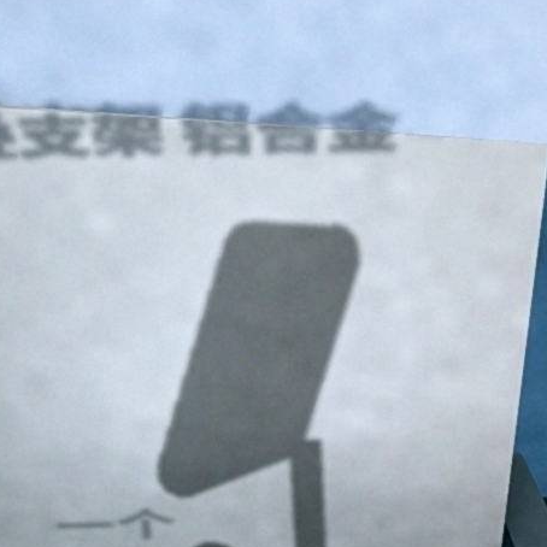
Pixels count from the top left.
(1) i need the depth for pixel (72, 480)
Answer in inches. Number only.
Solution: 2.9
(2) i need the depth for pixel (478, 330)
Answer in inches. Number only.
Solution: 2.7
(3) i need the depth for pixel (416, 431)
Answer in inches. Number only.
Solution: 2.9
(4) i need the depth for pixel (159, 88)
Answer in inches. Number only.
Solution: 2.4
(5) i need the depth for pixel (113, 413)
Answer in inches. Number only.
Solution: 2.8
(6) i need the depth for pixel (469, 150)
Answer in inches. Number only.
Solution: 2.5
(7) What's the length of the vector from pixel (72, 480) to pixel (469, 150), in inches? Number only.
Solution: 1.8
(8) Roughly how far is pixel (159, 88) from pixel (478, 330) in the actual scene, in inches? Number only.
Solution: 1.3
